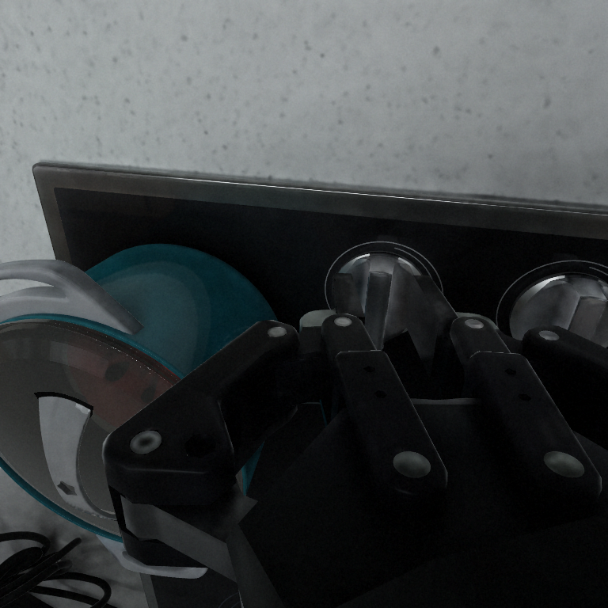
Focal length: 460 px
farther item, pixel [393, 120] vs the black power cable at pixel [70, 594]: the black power cable at pixel [70, 594]
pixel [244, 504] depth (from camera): 8.3cm
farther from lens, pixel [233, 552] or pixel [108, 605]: pixel [108, 605]
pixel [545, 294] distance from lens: 18.2cm
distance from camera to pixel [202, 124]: 19.1cm
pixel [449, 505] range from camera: 7.5cm
